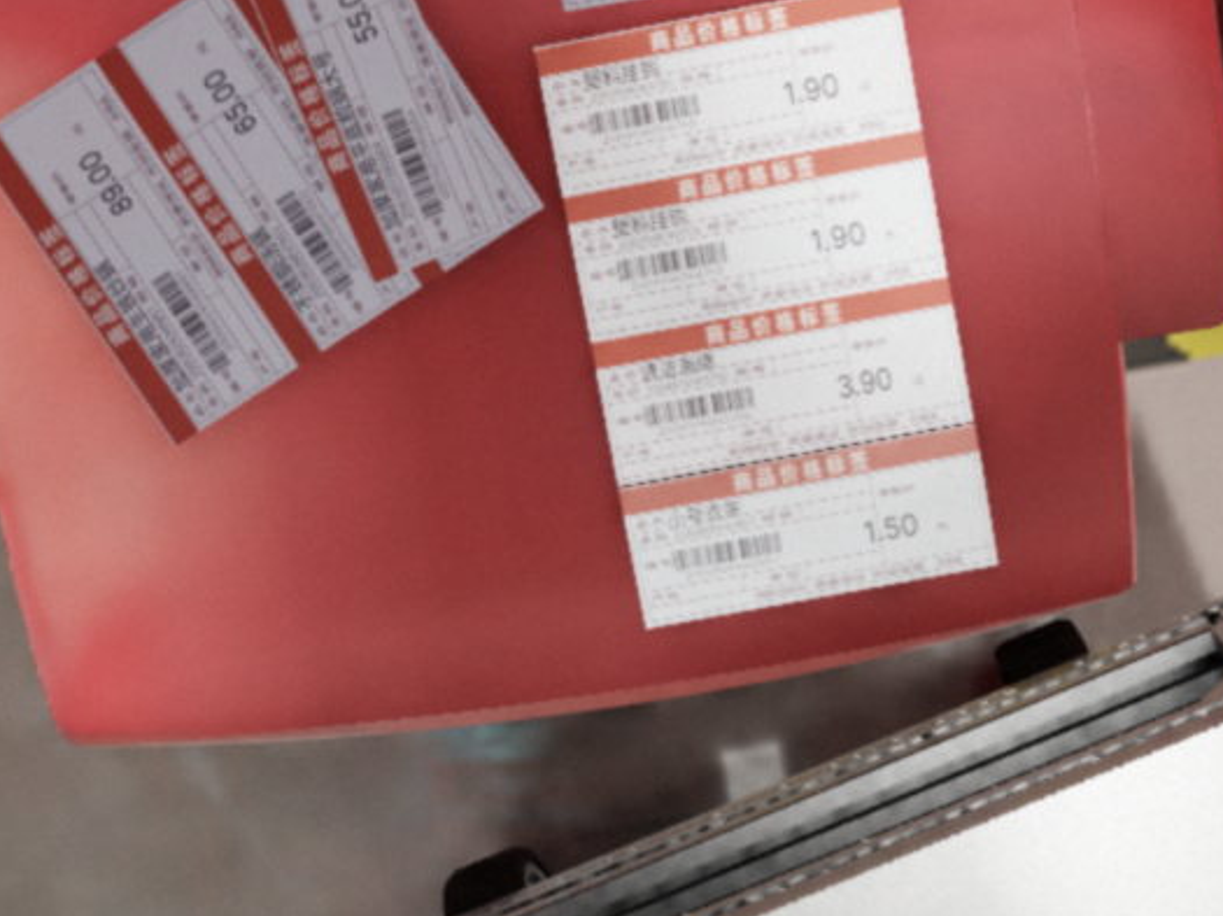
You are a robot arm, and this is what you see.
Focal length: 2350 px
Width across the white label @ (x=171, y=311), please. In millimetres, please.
Approximately 38 millimetres

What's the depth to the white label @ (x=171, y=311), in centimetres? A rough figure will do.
Approximately 60 centimetres

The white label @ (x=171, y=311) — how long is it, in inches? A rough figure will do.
Approximately 4 inches

